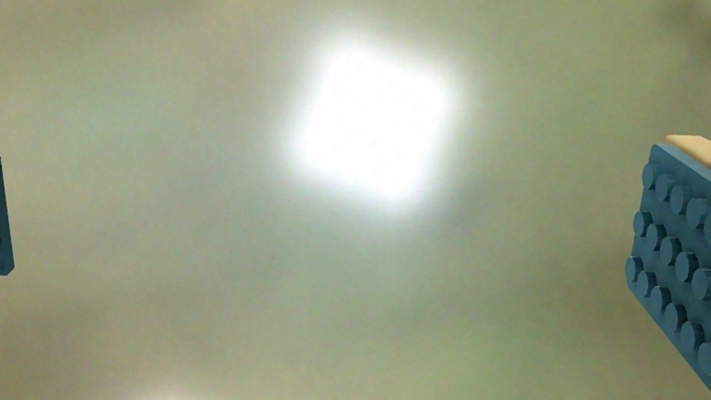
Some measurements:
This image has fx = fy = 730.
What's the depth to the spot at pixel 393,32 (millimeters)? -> About 637 mm.
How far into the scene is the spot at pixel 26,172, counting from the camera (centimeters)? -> About 70.7 cm.
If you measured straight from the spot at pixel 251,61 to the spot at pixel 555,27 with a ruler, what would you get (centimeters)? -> About 26.5 cm.
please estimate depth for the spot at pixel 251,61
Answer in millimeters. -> About 661 mm.
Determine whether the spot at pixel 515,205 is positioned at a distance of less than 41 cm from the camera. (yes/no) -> No.
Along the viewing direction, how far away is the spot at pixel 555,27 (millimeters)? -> About 612 mm.
